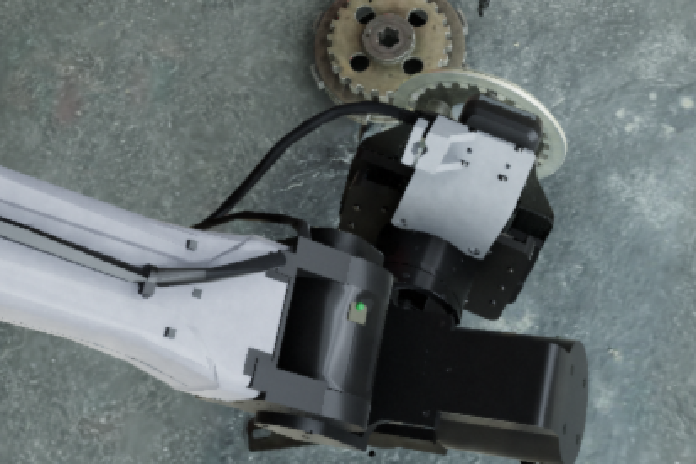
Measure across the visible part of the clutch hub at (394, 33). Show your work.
Real size ≈ 8.9 cm
Endpoints: (334, 71), (437, 8)
Size in the image = sqrt((437 - 334)^2 + (71 - 8)^2) = 121 px
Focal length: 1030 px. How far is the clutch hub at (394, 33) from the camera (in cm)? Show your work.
Depth = focal length * real size / size in the image = 1030 * 8.9 / 121 = 75.8 cm
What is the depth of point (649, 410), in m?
0.665
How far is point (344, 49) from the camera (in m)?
0.745
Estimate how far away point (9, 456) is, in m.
0.690
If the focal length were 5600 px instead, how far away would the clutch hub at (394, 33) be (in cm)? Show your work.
Depth = focal length * real size / size in the image = 5600 * 8.9 / 121 = 411.9 cm
